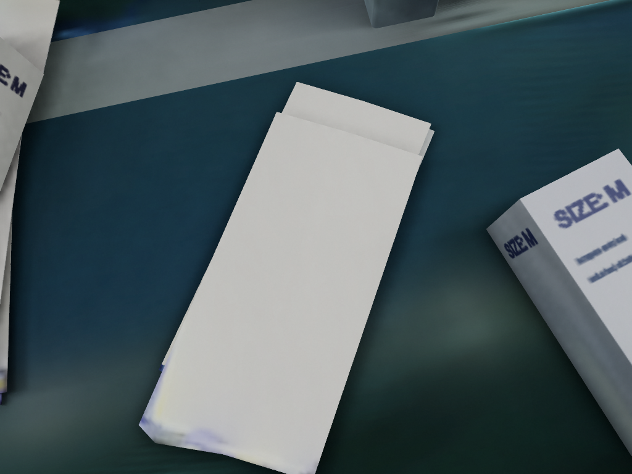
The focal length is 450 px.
Estimate the depth separation of the spot at (332, 69) relative to the spot at (618, 173). Measure in meters. Digits only. 0.072
Say which is more distant from the camera: the spot at (199, 460) or the spot at (268, 110). spot at (268, 110)
I'd like the distance from the camera to the spot at (425, 465). Measure in meters. Digits only. 0.205
